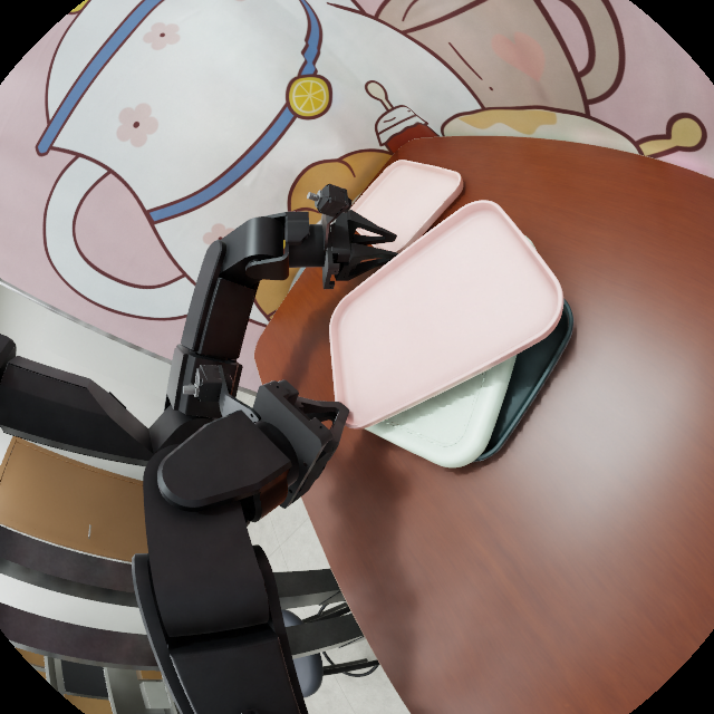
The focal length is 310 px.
The pink tray @ (463, 295) vs the spot at pixel (389, 288): is the first one nearer the camera? Yes or no? Yes.
How far back from the spot at pixel (442, 690) is the spot at pixel (304, 652) along the optical axis? 5.1 inches.
In this image, which is closer: the spot at pixel (527, 321) or the spot at pixel (452, 260)? The spot at pixel (527, 321).
Tell me how far into the scene the spot at pixel (512, 287) sits, measured from the camera. 8.9 inches.
what is distance of the spot at pixel (668, 336) to the camera 5.9 inches.
What's the distance between the spot at pixel (304, 652) and the pink tray @ (463, 295)? 19.1 inches.
Checking: how far is the spot at pixel (452, 260) from the spot at pixel (389, 288)? 3.2 inches.
